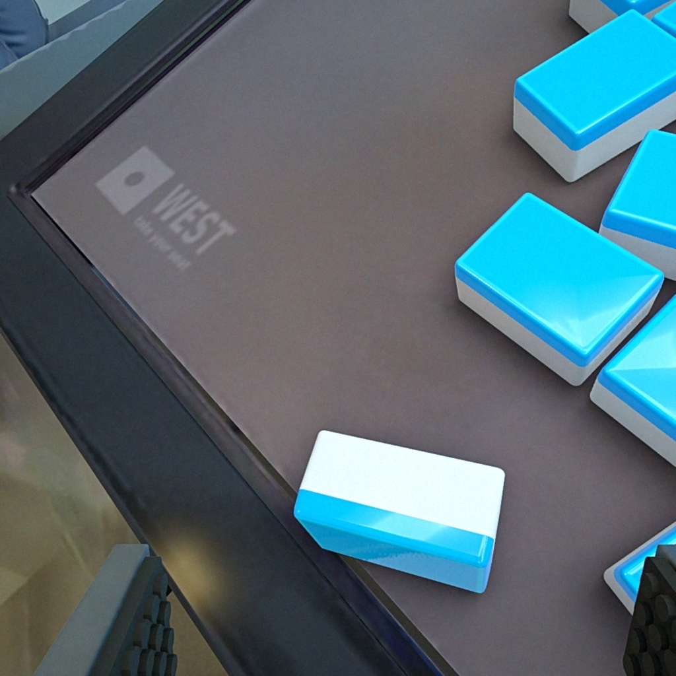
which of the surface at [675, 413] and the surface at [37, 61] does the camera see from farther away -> surface at [37, 61]
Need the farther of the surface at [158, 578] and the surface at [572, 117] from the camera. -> surface at [572, 117]
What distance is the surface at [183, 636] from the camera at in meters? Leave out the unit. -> 0.601
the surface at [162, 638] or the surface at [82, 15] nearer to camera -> surface at [162, 638]
